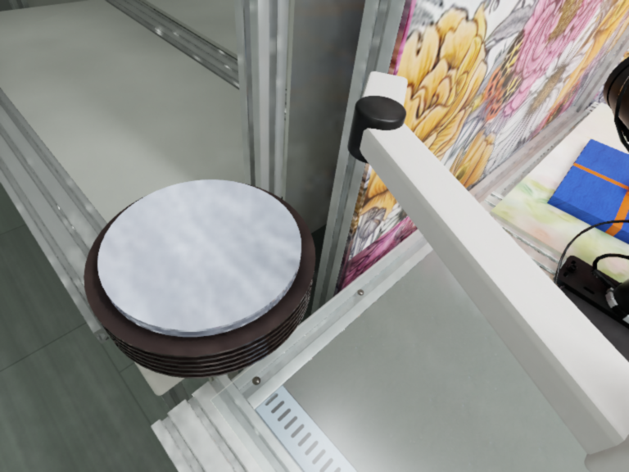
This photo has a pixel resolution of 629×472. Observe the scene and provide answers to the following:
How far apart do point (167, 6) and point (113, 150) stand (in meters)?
0.83

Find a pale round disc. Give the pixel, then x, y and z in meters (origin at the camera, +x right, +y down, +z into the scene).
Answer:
[174, 235], at (-0.138, 0.000, 0.358)

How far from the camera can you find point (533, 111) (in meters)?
0.77

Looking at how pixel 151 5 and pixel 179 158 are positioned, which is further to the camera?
pixel 151 5

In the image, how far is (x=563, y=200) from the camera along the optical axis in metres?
0.68

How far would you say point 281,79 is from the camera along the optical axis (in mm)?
413

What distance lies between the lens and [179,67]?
0.94 metres

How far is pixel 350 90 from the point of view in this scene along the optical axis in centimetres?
35.9

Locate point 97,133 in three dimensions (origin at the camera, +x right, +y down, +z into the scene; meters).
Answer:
(-0.428, -0.203, 0.714)

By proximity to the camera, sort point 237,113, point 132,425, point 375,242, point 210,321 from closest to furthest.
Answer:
point 210,321
point 375,242
point 237,113
point 132,425

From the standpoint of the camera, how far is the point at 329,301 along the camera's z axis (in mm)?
501

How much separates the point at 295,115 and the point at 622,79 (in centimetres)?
33.2

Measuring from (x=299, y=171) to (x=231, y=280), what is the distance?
0.25m

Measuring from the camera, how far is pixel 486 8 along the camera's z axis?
1.194ft

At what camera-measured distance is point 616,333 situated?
492mm

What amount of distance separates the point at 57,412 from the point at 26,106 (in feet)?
2.79

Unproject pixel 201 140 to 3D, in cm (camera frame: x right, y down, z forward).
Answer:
(-22.8, -19.3, 73.0)

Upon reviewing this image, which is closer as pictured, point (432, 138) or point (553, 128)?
point (432, 138)
